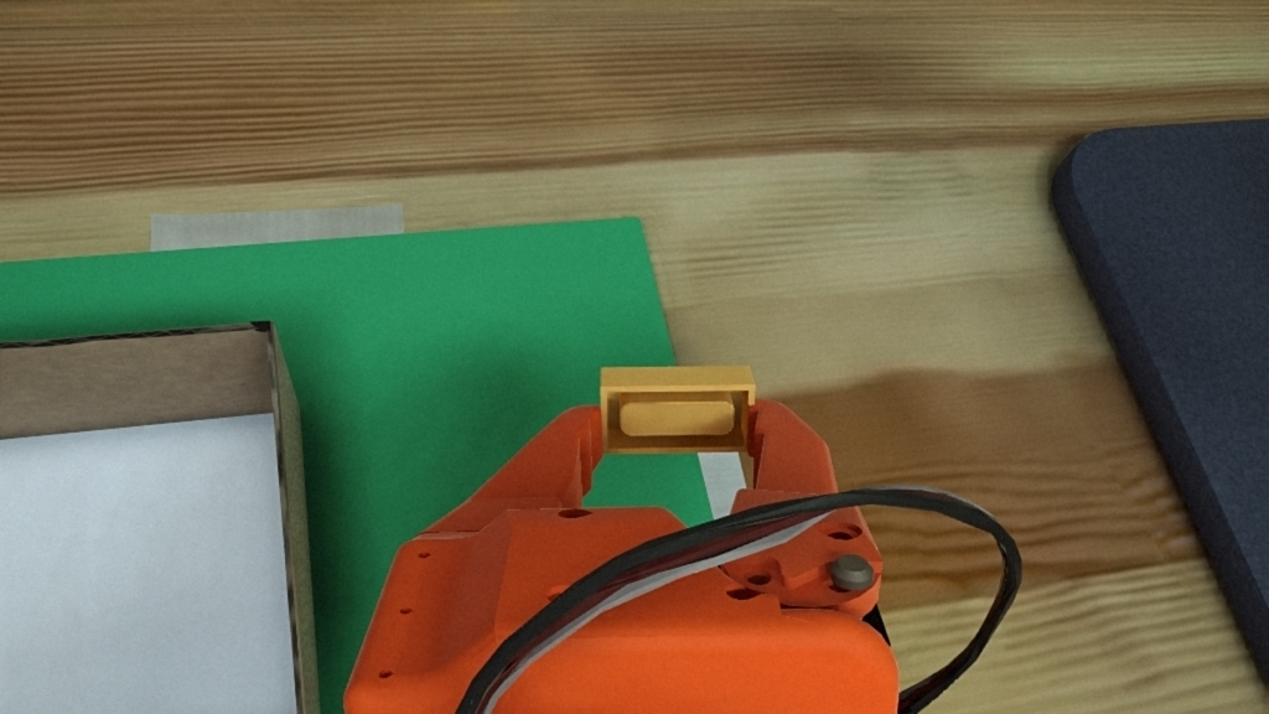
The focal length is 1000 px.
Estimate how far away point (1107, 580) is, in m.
0.330
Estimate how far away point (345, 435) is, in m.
0.291
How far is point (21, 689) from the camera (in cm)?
24.4
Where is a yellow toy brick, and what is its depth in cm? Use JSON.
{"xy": [700, 425], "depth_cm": 20.5}
